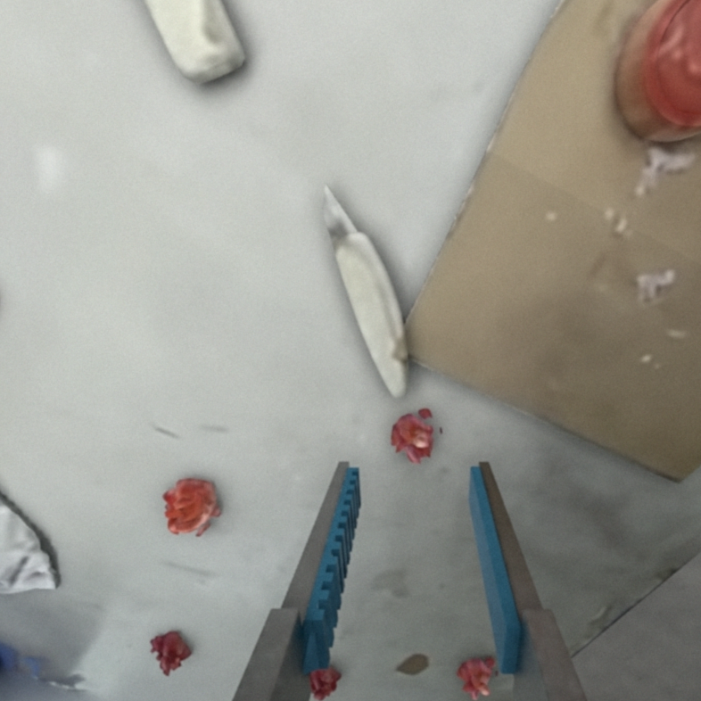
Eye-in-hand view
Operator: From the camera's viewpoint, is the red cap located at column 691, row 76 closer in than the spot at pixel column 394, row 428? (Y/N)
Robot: Y
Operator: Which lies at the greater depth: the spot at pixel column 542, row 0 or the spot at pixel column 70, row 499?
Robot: spot at pixel column 70, row 499
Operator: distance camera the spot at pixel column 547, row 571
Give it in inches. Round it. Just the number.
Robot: 6
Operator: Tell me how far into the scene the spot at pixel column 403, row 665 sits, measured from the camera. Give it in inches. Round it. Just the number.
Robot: 8
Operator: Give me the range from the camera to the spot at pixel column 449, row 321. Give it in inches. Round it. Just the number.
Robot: 5
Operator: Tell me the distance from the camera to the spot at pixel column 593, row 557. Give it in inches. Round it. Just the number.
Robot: 6
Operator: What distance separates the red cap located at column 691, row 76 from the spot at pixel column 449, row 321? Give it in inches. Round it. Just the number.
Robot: 4
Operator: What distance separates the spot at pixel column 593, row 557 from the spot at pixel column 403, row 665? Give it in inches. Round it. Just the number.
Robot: 5
